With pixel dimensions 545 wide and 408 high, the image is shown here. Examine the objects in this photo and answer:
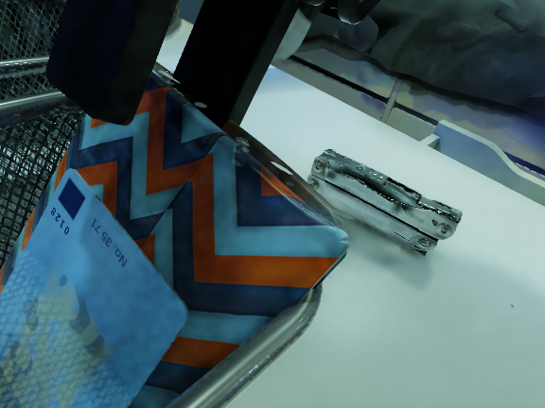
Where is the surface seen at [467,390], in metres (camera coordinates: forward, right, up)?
(0.173, 0.091, -0.087)

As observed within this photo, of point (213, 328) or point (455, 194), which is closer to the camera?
point (213, 328)

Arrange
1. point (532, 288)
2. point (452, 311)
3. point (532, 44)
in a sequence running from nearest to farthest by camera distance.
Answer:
point (452, 311) < point (532, 288) < point (532, 44)

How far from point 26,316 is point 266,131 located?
0.260m

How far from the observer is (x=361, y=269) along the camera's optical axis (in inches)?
8.59

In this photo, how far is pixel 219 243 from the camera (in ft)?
0.219

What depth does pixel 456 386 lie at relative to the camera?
0.569 ft

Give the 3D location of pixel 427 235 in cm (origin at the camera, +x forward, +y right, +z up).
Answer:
(22.6, 9.5, -2.0)

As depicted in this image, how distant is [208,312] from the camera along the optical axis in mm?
66

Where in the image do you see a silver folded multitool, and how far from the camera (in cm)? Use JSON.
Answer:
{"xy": [327, 174], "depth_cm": 24.0}

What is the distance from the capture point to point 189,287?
69 millimetres

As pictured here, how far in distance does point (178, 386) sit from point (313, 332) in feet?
0.400

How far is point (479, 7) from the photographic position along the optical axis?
50.38 inches

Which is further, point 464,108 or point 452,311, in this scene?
point 464,108

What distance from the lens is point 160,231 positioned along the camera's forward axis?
7.4 centimetres

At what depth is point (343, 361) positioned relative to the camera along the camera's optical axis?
17.2 centimetres

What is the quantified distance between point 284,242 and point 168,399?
4.1 cm

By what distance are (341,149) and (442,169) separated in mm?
89

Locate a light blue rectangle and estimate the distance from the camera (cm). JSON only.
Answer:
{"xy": [76, 314], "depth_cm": 8.1}
